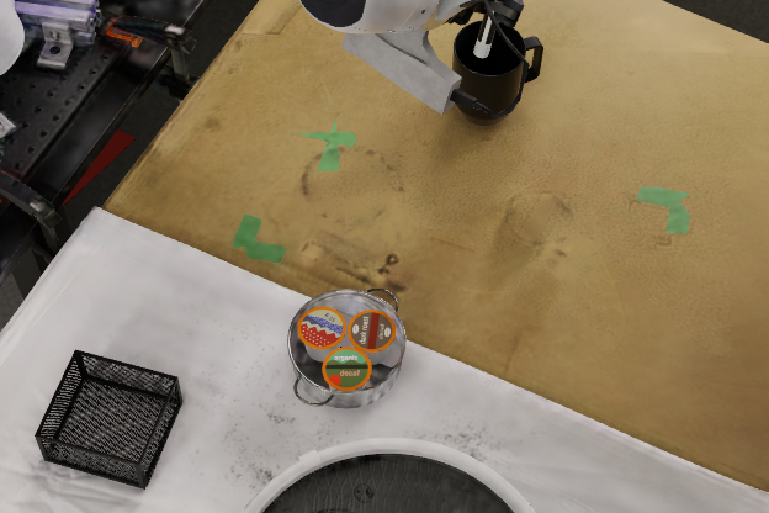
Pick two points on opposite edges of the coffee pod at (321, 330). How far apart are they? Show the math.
Real span ≈ 5.0 cm
Opposite edges: (304, 345), (340, 314)
Apparent span = √((340 - 304)² + (345 - 314)²) = 48 px
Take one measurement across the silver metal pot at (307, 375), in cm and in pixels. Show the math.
Real span ≈ 12.6 cm
Opposite edges: (339, 290), (356, 408)
Apparent span = √((356 - 339)² + (408 - 290)²) = 119 px
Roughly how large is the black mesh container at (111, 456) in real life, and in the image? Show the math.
Real span ≈ 12.1 cm
Opposite edges: (50, 401), (168, 435)
Apparent span = √((168 - 50)² + (435 - 401)²) = 123 px
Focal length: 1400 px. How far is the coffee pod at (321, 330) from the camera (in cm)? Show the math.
Depth = focal length · real span / apparent span = 1400 · 5.0 / 48 = 145.8 cm
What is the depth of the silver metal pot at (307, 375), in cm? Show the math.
Depth = focal length · real span / apparent span = 1400 · 12.6 / 119 = 148.2 cm
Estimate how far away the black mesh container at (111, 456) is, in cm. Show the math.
Depth = focal length · real span / apparent span = 1400 · 12.1 / 123 = 137.7 cm
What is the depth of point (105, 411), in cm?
143.6
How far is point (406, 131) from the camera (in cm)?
164.4
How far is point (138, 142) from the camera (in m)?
2.487
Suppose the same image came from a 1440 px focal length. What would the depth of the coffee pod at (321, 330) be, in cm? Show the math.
Depth = focal length · real span / apparent span = 1440 · 5.0 / 48 = 150.0 cm
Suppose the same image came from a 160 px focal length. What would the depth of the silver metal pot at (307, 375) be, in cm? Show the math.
Depth = focal length · real span / apparent span = 160 · 12.6 / 119 = 16.9 cm
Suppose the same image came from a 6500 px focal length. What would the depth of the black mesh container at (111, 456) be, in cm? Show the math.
Depth = focal length · real span / apparent span = 6500 · 12.1 / 123 = 639.4 cm
